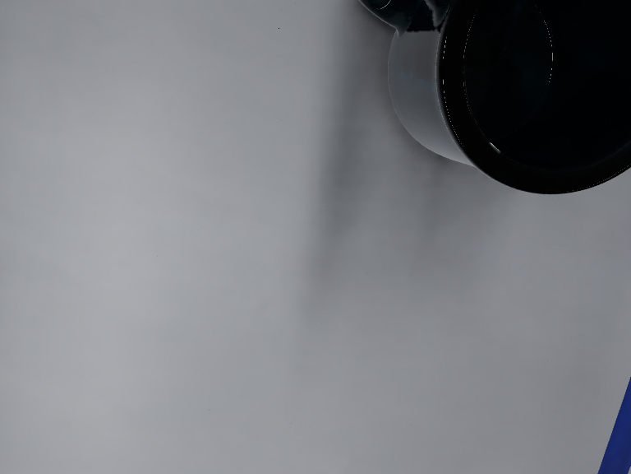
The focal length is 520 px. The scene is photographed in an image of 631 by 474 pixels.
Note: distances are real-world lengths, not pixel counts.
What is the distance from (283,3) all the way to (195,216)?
0.387ft

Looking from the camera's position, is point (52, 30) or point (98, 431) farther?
point (98, 431)

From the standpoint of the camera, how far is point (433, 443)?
344 mm

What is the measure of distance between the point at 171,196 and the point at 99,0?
0.327 feet

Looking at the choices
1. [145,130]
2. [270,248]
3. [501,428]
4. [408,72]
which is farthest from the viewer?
[501,428]

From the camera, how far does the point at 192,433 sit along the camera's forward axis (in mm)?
318

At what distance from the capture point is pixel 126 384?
30.4 centimetres

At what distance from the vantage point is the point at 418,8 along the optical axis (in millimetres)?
240

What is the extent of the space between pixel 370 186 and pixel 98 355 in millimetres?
181

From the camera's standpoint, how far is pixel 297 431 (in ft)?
1.075

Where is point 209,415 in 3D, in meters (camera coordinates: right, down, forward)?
(-0.064, 0.108, 0.317)

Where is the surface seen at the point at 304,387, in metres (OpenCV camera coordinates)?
(-0.007, 0.092, 0.320)

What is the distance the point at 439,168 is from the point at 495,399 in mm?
159

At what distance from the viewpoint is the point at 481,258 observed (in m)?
0.314

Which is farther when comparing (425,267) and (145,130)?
(425,267)

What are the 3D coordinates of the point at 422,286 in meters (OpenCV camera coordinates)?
(0.064, 0.030, 0.313)

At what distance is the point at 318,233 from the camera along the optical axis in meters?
0.296

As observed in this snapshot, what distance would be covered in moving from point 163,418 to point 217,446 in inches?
1.49

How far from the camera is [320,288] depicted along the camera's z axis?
1.000 feet

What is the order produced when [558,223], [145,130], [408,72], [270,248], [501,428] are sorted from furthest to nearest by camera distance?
[501,428] > [558,223] > [270,248] > [145,130] > [408,72]

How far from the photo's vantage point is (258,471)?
331 mm

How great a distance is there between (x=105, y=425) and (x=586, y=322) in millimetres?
304

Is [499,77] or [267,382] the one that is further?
[267,382]
